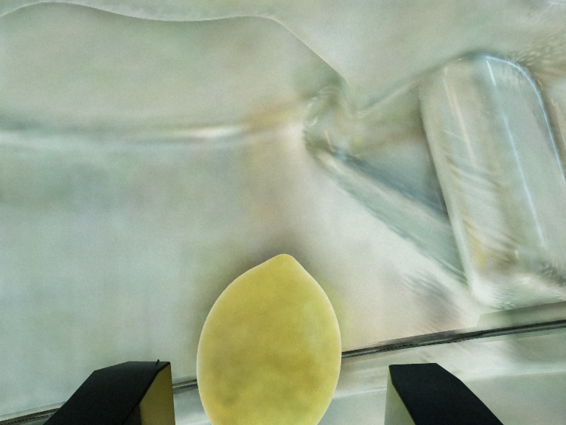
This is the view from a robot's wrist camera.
Taking depth into account, the yellow lemon at column 293, row 341 and the surface at column 340, row 361 are 0.020 metres apart.
Out of the yellow lemon at column 293, row 341 and the surface at column 104, row 346, closest to the camera is the yellow lemon at column 293, row 341.
From the look of it, the surface at column 446, row 162 is 0.124 metres from the camera.
The real-world distance between the surface at column 253, row 384 and the surface at column 446, row 162 is approximately 0.076 metres.
Of the surface at column 208, row 61 and the surface at column 501, row 25, the lower depth value goes to the surface at column 501, row 25.
The camera depth at the surface at column 340, row 361 is 0.126 metres.
